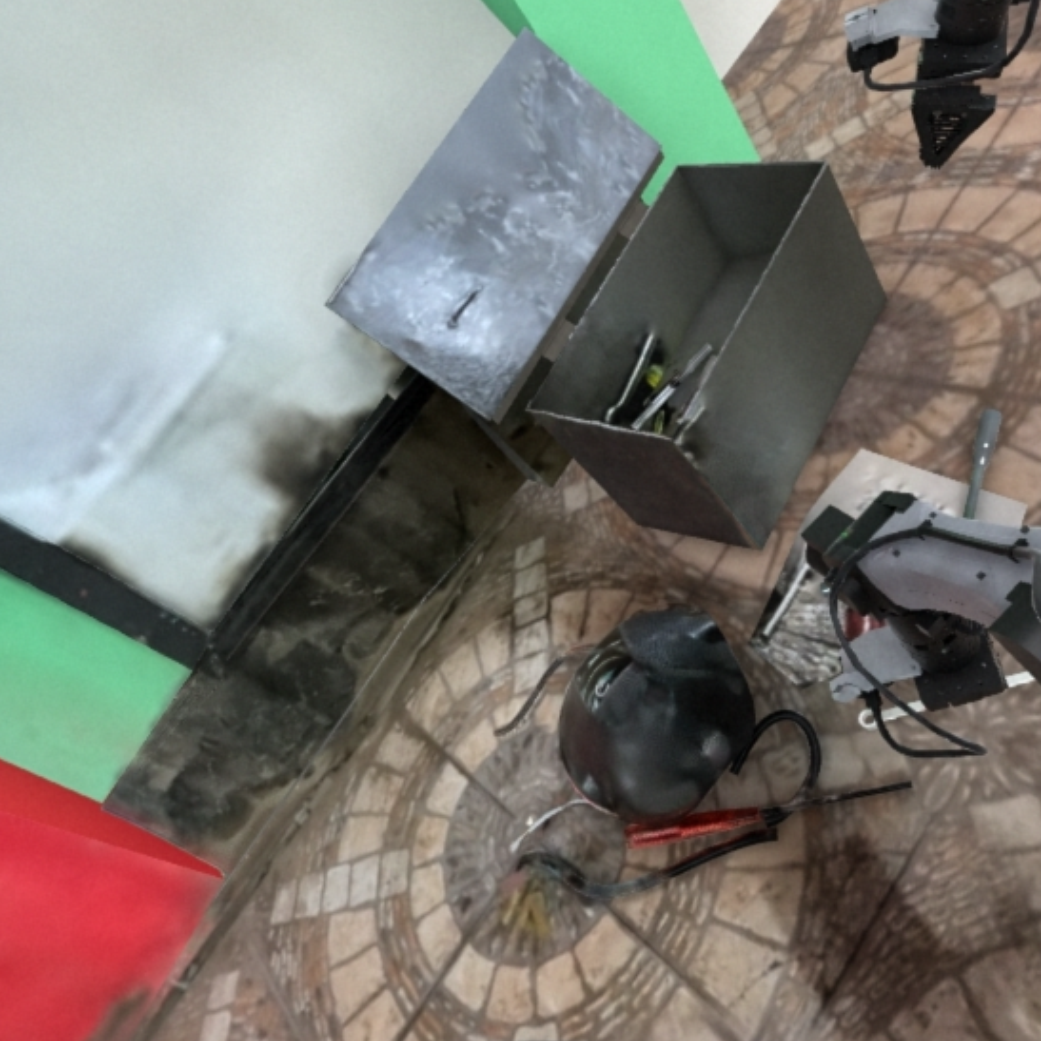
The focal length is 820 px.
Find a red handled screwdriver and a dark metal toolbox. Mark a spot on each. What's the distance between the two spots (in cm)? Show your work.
Red handled screwdriver: pixel (705, 826), depth ≈ 87.5 cm
Dark metal toolbox: pixel (805, 305), depth ≈ 102.5 cm
Difference in the image plane ≈ 61.6 cm
Depth difference = 102.5 − 87.5 = 15.0 cm
Total distance = √(difference in the image plane² + depth difference²) = √(61.6² + 15.0²) = 63.4 cm
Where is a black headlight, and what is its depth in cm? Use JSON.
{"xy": [636, 699], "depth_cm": 85.1}
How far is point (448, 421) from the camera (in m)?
1.25
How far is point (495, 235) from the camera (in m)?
1.03
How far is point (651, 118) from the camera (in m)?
1.31
